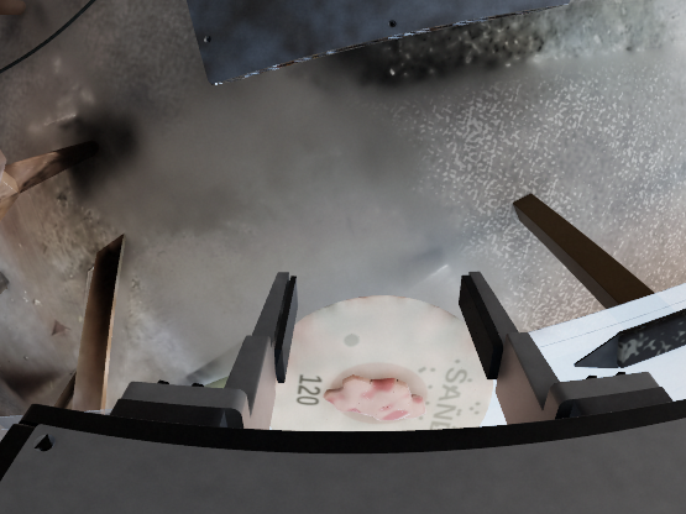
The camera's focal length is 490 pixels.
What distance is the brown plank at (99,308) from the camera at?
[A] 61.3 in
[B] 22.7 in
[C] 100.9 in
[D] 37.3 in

[D] 37.3 in

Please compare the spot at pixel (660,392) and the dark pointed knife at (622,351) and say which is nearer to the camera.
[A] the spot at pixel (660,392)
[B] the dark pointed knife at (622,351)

[A] the spot at pixel (660,392)

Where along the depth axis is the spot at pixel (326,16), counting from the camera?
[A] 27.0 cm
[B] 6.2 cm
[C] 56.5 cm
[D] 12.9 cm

[C] 56.5 cm

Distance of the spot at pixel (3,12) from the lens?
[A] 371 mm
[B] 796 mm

[B] 796 mm

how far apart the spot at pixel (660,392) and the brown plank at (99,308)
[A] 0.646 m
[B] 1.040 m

[B] 1.040 m

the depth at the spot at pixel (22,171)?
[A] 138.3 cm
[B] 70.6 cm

[B] 70.6 cm

